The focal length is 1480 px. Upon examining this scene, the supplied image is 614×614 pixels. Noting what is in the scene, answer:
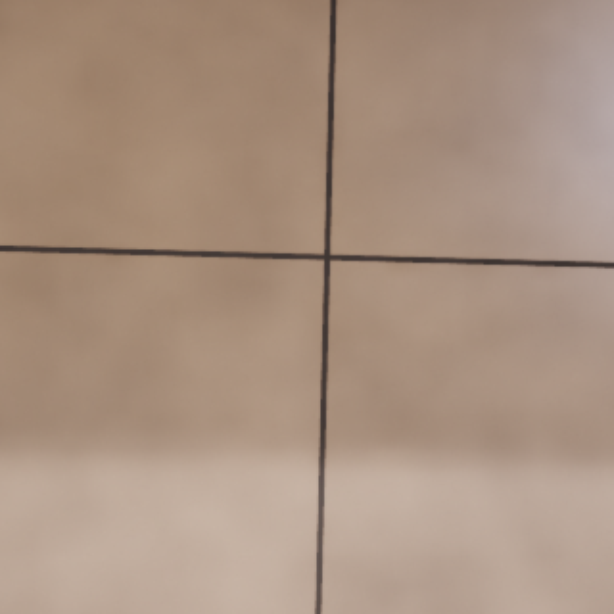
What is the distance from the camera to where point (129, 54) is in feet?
3.285

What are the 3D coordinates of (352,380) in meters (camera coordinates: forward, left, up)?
(0.991, -0.030, -0.050)

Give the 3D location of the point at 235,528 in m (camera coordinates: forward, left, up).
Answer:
(0.986, 0.048, -0.147)

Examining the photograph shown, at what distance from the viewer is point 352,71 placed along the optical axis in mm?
1001

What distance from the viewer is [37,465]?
98.8 centimetres

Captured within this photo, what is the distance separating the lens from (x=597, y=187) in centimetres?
99.8

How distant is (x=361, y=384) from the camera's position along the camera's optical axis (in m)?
0.991

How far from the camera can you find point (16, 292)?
0.993 metres

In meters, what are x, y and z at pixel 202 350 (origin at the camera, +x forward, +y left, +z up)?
(0.992, 0.070, -0.029)

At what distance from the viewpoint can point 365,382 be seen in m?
0.991

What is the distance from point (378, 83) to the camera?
1001mm

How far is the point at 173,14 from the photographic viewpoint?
100.3cm
